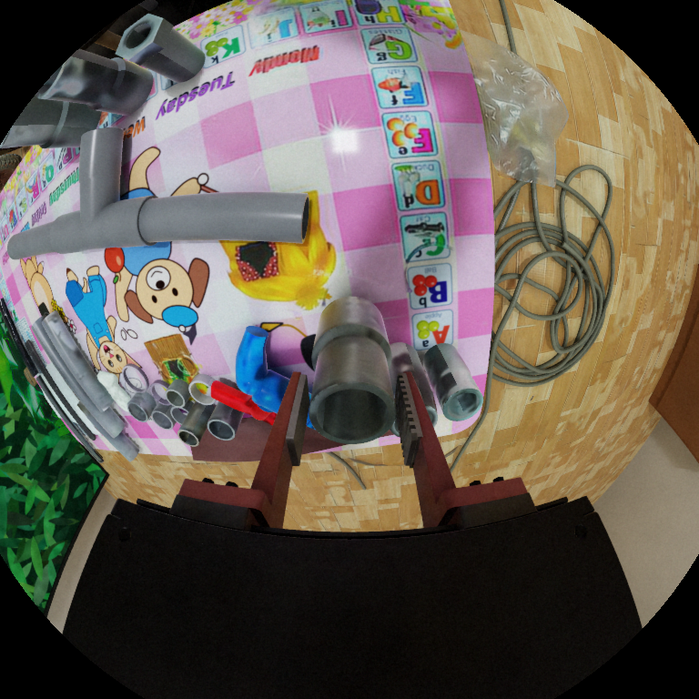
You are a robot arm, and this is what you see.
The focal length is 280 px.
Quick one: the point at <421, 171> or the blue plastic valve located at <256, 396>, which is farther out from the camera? The more distant is the blue plastic valve located at <256, 396>.
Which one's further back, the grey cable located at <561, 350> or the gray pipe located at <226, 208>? The grey cable lies farther out.
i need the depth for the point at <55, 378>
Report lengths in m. 0.247 meters, roughly.
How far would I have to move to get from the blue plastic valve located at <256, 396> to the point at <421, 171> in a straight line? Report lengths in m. ~0.208 meters
